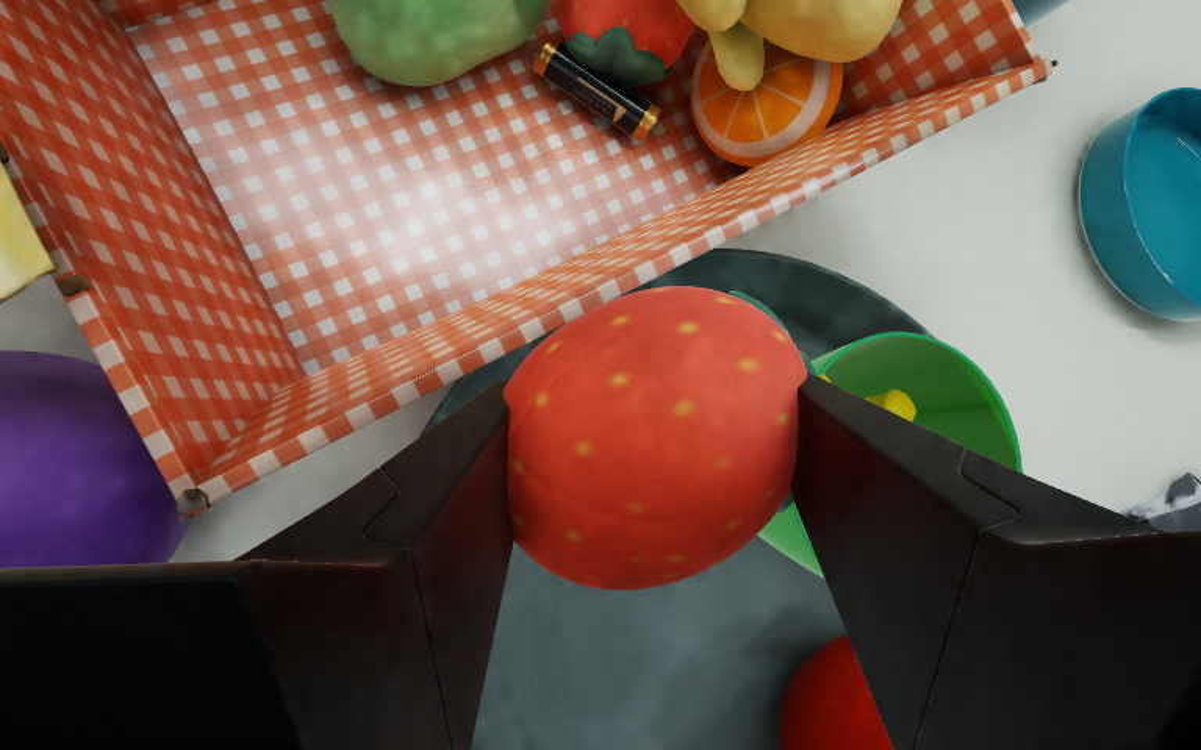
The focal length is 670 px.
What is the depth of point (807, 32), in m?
0.211
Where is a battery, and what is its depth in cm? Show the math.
Location: (595, 92)
Endpoints: (539, 50), (651, 127)
Size in pixels = √((651 − 539)² + (127 − 50)²) = 136 px
Actual size ≈ 4.9 cm
Depth = focal length × actual size ÷ size in pixels = 670 × 4.9 ÷ 136 = 24.1 cm
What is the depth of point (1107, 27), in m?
0.355
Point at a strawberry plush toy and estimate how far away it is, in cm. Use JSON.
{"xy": [645, 400], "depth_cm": 9.0}
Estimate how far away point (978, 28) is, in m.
0.214
